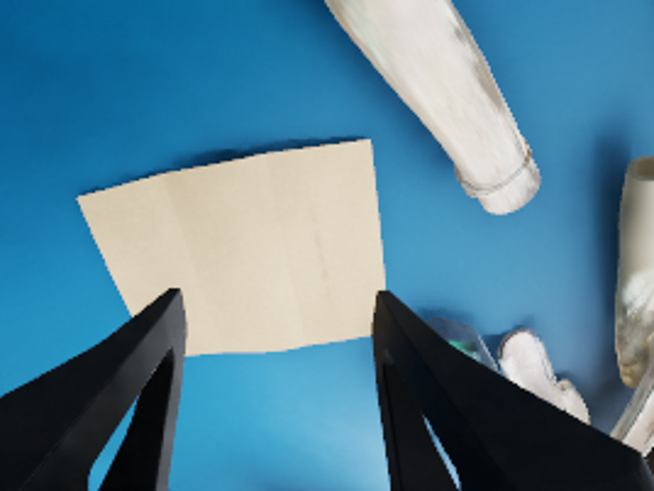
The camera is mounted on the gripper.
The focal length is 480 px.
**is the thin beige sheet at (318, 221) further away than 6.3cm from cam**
yes

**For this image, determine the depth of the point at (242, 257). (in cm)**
approximately 16.1cm

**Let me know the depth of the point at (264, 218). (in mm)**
approximately 152mm

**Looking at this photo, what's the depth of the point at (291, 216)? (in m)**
approximately 0.153m

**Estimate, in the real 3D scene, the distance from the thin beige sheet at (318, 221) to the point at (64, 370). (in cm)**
approximately 10.0cm

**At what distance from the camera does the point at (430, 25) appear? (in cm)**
approximately 9.7cm

